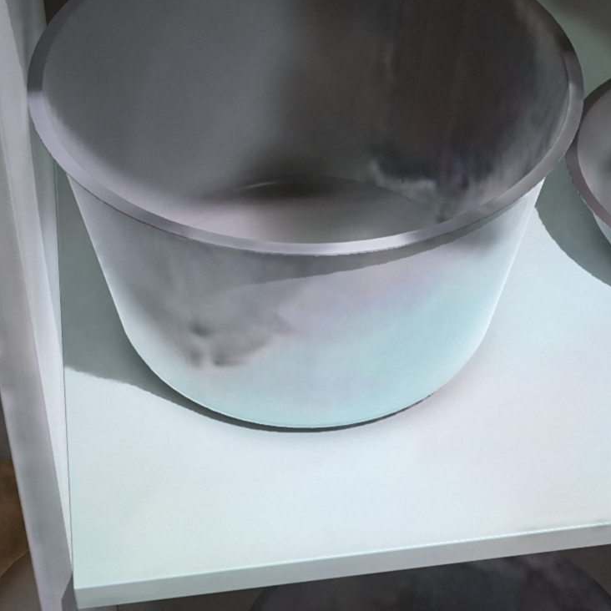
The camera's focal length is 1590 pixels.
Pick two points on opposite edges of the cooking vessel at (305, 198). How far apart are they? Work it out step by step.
Actual size ≈ 20.5 cm
Edge pixels: (75, 198), (536, 198)
Size in pixels = 536 − 75 = 461 px
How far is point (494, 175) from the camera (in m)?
0.844
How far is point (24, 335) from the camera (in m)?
0.614
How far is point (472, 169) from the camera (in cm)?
86.3
